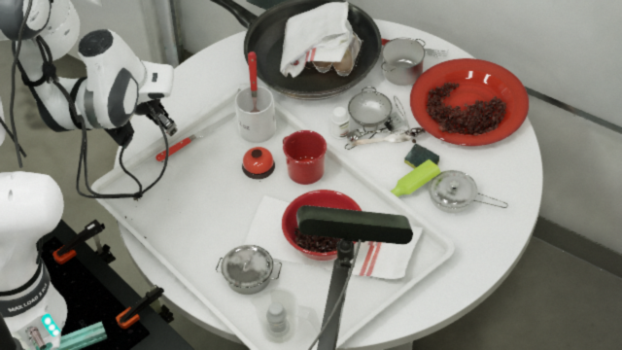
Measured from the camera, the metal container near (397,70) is 2.61 m away.
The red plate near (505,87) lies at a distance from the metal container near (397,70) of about 0.24 m.
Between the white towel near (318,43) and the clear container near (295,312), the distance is 0.70 m.
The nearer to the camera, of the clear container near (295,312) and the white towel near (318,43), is the clear container.
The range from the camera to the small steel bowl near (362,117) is 2.60 m.
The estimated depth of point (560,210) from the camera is 3.12 m.
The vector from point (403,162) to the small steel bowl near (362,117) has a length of 0.15 m.
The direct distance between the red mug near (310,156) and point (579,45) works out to 0.67 m.
